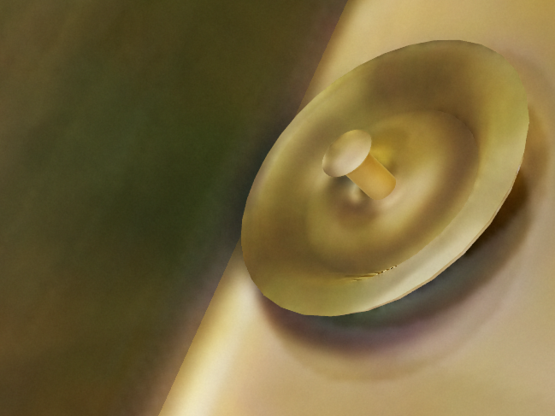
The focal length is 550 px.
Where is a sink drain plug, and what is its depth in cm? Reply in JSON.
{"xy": [313, 205], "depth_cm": 15.3}
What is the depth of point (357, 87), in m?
0.154
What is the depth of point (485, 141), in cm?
11.9
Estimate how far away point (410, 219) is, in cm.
12.7
